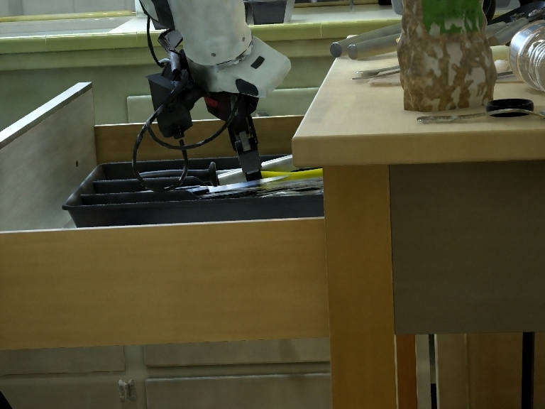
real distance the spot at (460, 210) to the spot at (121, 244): 0.34 metres
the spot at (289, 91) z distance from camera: 3.10 metres
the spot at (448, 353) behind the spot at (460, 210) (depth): 1.35 metres
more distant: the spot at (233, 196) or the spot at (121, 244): the spot at (233, 196)
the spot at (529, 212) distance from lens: 1.72 metres
